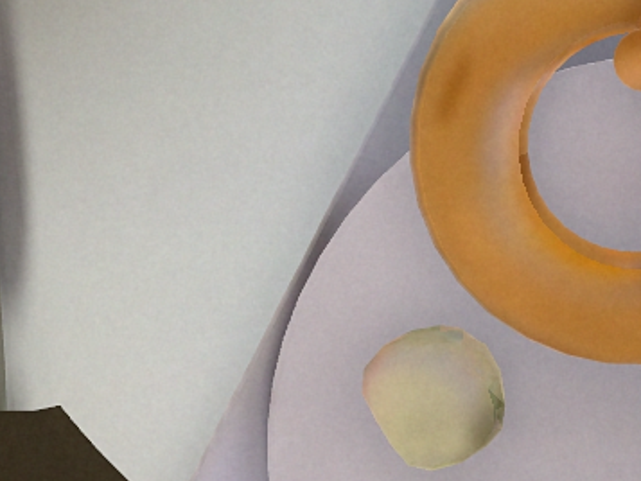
Depth estimate for the spot at pixel <523, 24>, please.
It's roughly 135mm from the lens.
Does the spot at pixel <539, 20> appear closer to the camera than the spot at pixel <365, 157> in this picture?
yes
Depth reading at the spot at pixel <422, 282>?
That's 160mm.
Give me the depth of the spot at pixel <367, 162>.
Around 170mm.
Estimate how far from the lens the spot at pixel <521, 381> is.
Maybe 161mm.
Could you estimate how far the spot at pixel <449, 205> is from the camera?
The spot at pixel <449, 205> sits about 141mm away.
